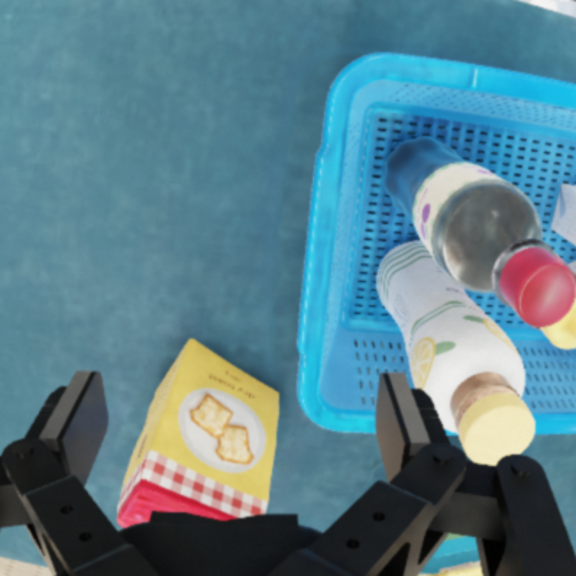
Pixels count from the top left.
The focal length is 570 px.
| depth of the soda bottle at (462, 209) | 0.273m |
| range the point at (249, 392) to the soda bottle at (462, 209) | 0.283m |
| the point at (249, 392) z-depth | 0.493m |
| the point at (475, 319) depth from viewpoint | 0.327m |
